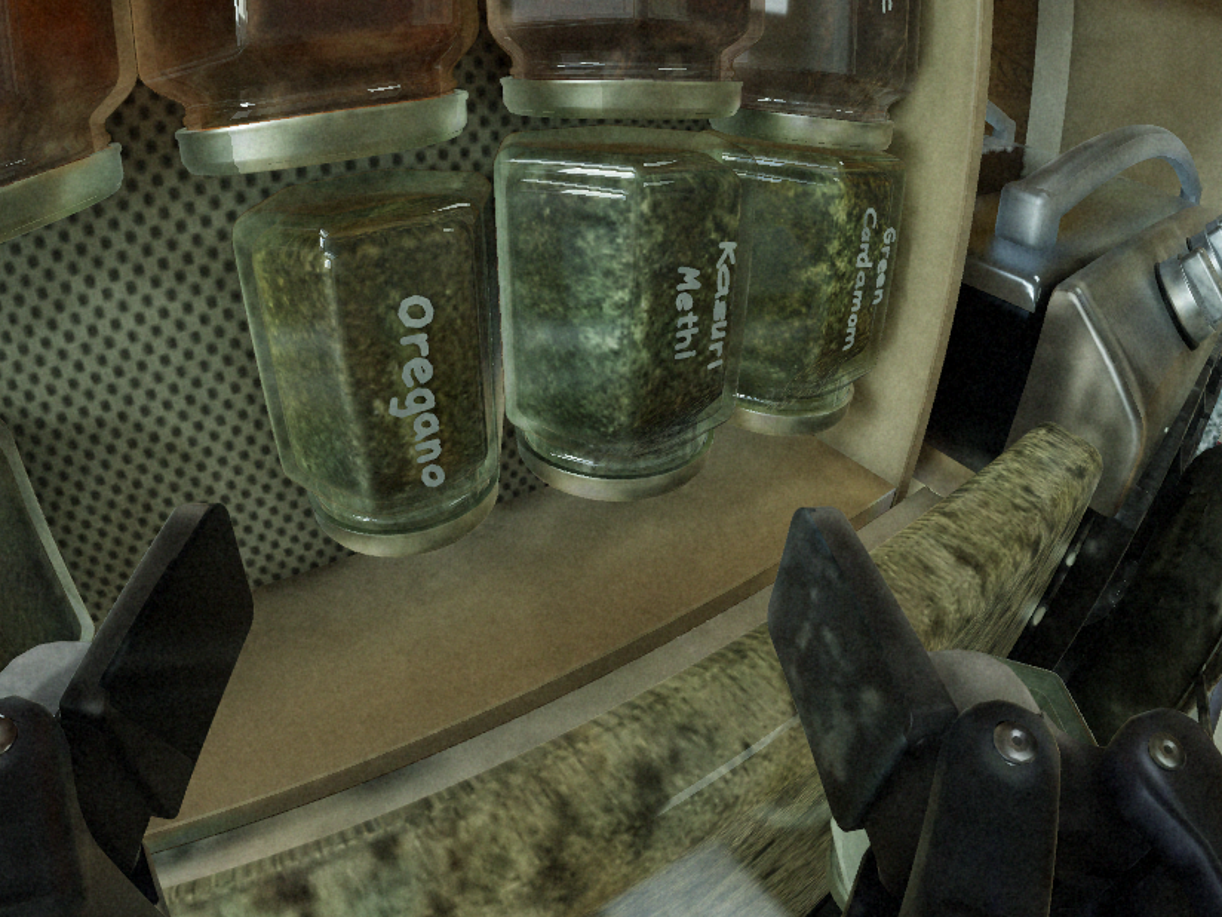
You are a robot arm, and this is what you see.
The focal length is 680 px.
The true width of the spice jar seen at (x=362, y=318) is 5.9 centimetres.
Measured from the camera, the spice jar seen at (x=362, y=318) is 13.6 centimetres away.
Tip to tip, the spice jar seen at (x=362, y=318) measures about 9.1 centimetres.
